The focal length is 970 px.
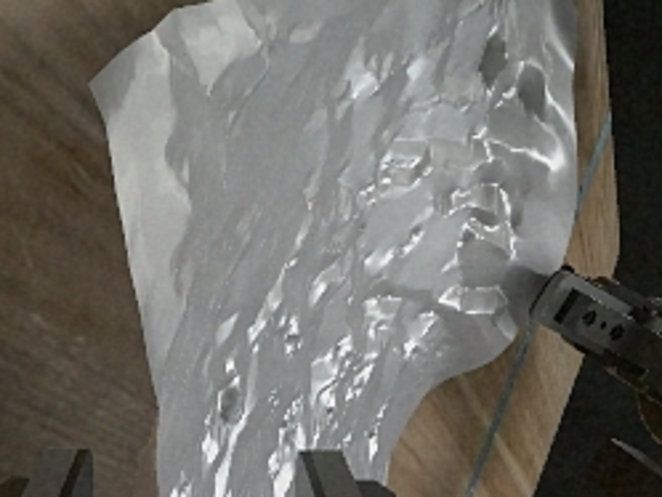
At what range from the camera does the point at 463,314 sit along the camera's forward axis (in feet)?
1.24

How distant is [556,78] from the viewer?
14.72 inches

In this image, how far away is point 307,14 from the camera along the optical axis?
240 millimetres

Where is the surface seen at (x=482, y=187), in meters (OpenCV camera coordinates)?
(0.054, -0.021, 0.368)

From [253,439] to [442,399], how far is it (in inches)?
8.60

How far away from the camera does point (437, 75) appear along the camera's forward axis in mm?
330

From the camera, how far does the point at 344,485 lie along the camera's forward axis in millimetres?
136

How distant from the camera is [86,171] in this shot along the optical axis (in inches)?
7.66

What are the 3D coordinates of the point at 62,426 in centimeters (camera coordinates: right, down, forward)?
(-5.9, 3.9, 20.4)

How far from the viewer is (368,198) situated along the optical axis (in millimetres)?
311

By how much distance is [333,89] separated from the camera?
0.27 metres

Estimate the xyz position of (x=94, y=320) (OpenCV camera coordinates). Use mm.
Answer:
(-52, 16, 207)

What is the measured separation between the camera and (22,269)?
183 millimetres
